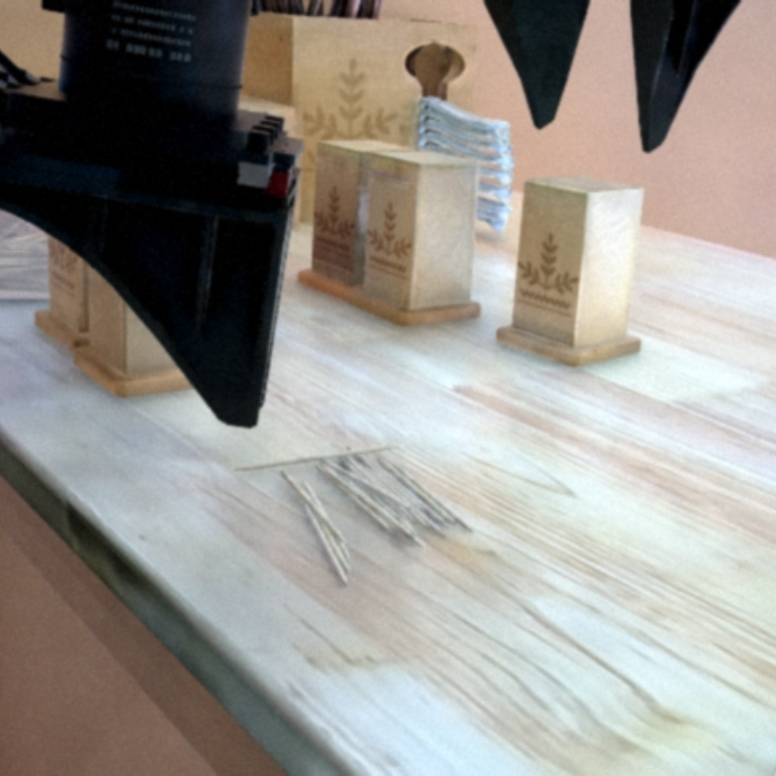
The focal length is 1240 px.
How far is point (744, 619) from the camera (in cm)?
36.7
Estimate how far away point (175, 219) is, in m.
0.40
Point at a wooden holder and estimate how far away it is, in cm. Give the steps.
Location: (576, 286)
Edge pixels: (569, 347), (584, 176)
Size in the image = √((584 − 569)² + (347 − 176)²) = 172 px
Actual size ≈ 8.6 cm
Distance = focal length × actual size / size in the image = 1240 × 8.6 / 172 = 62.0 cm
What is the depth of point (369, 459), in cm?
46.3
